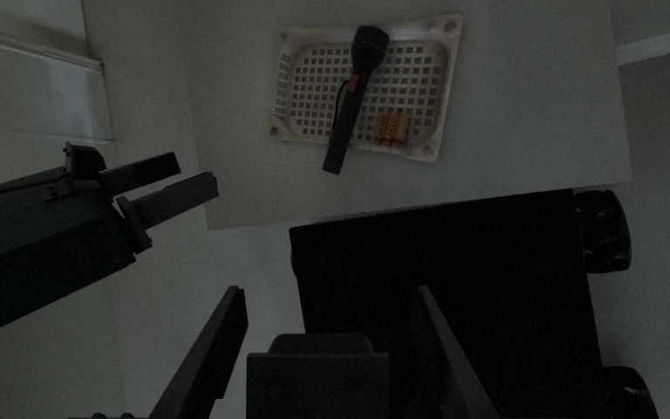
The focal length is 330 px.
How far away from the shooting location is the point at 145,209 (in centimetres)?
25.8

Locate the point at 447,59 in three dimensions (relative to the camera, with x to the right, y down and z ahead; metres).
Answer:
(0.150, -0.200, 0.436)

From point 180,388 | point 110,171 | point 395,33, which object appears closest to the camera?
point 180,388

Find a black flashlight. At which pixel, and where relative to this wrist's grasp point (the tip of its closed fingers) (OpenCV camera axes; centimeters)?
(366, 44), offset (4.6, -26.8, 27.5)

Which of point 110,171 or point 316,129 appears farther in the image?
point 316,129

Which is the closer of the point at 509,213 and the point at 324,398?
the point at 324,398

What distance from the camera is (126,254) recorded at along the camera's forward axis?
236 mm

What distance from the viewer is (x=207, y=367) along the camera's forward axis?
11.8 centimetres

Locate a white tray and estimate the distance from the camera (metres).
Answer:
(440, 33), 0.411 metres

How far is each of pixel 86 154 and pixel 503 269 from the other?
23.11 inches

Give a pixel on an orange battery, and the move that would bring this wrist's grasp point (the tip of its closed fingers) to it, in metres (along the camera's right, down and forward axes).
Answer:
(402, 120), offset (0.098, -0.172, 0.297)

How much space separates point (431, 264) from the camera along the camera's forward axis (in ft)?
2.009

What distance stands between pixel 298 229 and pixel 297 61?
0.355 meters

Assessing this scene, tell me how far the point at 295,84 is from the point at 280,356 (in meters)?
0.546

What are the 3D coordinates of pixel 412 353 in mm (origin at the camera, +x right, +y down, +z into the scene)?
(92, 171, 389)

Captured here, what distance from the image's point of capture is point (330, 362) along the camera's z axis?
6.2 centimetres

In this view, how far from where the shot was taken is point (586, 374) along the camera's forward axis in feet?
1.684

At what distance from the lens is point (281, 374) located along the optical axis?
0.062 meters

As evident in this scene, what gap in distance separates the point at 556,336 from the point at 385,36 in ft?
1.754

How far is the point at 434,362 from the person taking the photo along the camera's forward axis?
4.79 inches
